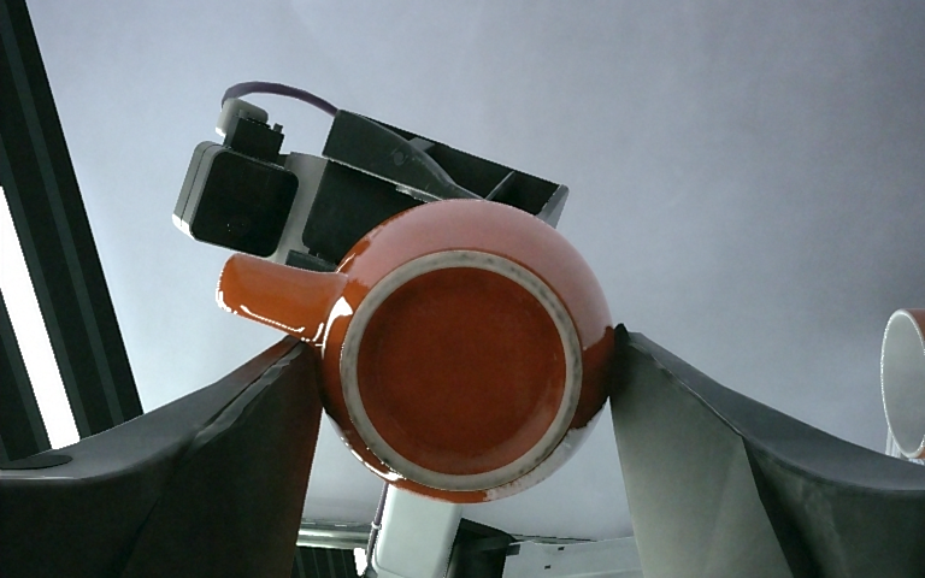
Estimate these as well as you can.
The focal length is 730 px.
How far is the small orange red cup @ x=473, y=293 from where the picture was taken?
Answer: 11.6 cm.
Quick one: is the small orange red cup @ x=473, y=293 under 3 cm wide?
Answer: No.
